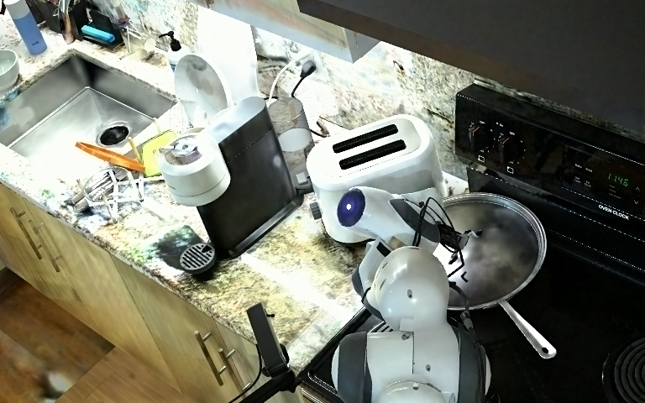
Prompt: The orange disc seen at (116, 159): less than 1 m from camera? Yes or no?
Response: No

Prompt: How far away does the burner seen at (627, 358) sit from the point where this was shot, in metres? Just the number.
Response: 2.01

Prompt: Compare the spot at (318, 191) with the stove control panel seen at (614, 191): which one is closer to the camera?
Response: stove control panel seen at (614, 191)

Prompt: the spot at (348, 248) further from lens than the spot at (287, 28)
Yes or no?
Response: Yes

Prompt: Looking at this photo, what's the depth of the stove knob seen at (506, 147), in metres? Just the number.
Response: 2.15

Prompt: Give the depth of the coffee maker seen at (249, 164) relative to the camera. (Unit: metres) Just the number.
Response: 2.45

